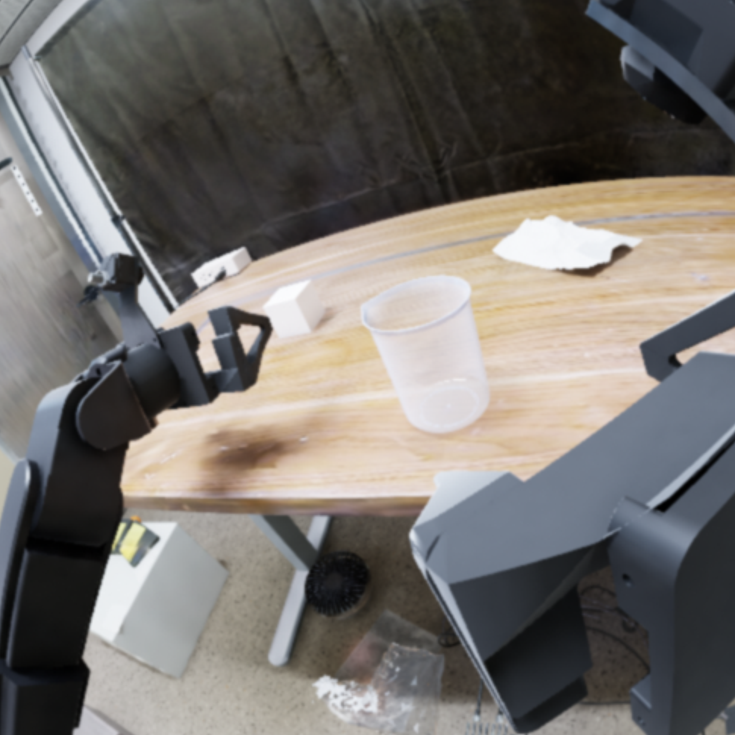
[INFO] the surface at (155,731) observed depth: 87.3 cm
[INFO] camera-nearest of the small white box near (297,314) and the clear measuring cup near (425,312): The clear measuring cup
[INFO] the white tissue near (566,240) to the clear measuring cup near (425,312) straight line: 27.5 cm
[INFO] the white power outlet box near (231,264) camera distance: 97.7 cm
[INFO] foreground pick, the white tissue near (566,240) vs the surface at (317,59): The white tissue near (566,240)
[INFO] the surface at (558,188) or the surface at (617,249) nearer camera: The surface at (617,249)
